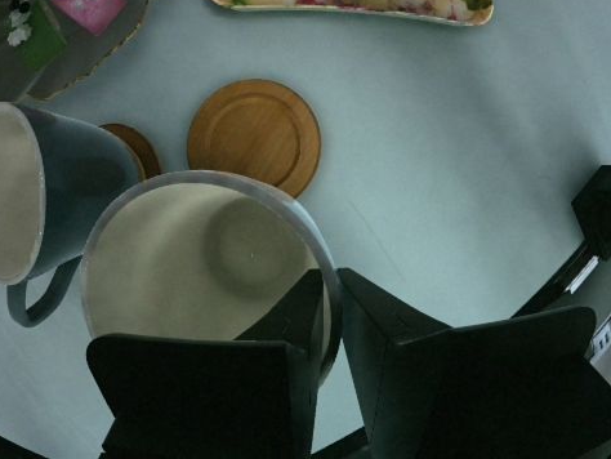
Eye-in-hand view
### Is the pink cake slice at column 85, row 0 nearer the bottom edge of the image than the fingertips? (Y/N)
N.

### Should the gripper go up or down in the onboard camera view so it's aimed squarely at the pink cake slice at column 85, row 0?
Up.

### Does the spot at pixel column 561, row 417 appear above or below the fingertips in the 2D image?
Below.

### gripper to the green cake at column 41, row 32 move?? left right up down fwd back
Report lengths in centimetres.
19.8 cm to the left / 13.1 cm up / 10.0 cm forward.

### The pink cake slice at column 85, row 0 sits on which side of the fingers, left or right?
Left.

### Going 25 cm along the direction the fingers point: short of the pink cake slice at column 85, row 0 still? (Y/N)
N.

